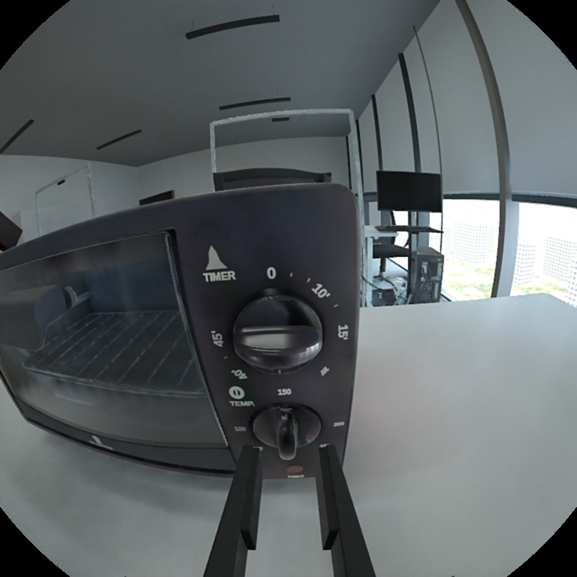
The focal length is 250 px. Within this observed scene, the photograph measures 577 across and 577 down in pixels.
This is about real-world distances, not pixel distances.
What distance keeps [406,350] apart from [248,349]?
11.82 inches

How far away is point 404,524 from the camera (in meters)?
0.102

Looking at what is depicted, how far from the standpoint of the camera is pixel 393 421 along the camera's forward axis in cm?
20.2

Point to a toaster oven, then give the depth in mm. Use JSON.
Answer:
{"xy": [113, 306], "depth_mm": 93}

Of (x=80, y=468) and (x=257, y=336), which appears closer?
(x=257, y=336)

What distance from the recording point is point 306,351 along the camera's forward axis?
3.24 inches

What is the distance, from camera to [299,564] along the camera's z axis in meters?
0.086

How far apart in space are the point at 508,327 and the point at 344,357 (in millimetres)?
430

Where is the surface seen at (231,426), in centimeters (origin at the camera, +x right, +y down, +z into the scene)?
(-3.0, 7.2, 11.4)

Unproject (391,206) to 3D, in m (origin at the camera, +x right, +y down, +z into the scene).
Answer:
(0.802, -0.633, 1.753)

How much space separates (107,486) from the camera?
125mm

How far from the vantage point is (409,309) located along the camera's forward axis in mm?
439

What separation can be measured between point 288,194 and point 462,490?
0.760 ft

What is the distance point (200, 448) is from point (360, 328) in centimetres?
31.8

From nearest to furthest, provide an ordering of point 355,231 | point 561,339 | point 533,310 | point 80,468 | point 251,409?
point 355,231 < point 251,409 < point 80,468 < point 561,339 < point 533,310

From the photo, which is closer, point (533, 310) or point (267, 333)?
point (267, 333)

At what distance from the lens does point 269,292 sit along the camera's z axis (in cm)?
9.1

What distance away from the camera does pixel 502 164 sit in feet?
3.556
